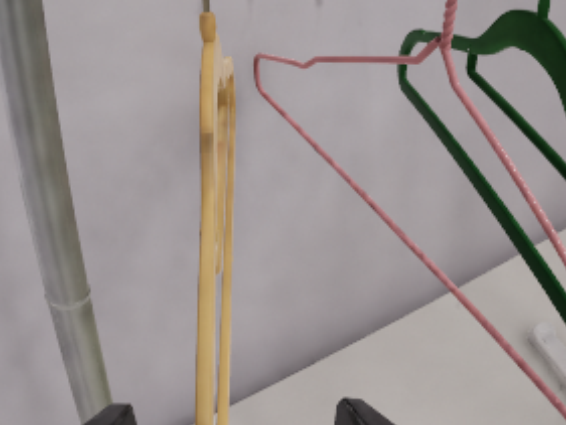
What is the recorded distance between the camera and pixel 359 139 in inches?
25.06

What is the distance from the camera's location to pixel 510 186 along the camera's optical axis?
0.84m

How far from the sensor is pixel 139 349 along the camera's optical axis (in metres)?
0.59

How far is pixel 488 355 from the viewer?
2.387ft

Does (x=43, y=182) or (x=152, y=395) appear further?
(x=152, y=395)

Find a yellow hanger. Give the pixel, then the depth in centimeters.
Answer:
(210, 79), 24.4 centimeters

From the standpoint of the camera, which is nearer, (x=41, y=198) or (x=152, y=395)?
(x=41, y=198)

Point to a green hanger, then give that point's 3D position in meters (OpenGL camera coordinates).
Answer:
[528, 39], at (0.133, 0.097, -0.324)

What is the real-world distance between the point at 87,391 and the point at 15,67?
7.07 inches

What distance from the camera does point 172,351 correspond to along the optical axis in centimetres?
62.0

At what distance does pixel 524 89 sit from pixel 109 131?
0.53 metres

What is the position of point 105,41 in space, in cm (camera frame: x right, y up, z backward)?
(-12.6, 12.7, -44.1)

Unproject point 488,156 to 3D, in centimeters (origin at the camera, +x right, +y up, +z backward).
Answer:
(25.9, 7.6, -78.0)

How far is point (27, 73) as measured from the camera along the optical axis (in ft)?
0.76

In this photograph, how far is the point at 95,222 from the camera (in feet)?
1.65

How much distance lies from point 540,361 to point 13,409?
1.957 feet

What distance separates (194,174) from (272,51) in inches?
4.89

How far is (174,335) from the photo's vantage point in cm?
61.2

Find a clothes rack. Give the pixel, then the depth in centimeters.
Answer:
(15,9), 21.9 centimeters

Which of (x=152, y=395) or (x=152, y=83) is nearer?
(x=152, y=83)
